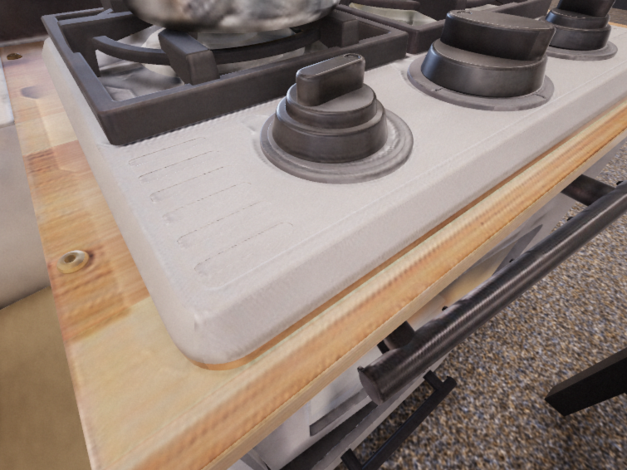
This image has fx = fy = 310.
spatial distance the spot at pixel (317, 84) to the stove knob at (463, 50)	8.1 cm
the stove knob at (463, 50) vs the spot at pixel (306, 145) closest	The spot at pixel (306, 145)
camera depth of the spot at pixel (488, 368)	57.7 cm
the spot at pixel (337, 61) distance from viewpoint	8.5 cm
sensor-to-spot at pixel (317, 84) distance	7.9 cm
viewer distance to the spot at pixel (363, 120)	8.5 cm
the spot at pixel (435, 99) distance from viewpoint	12.0 cm
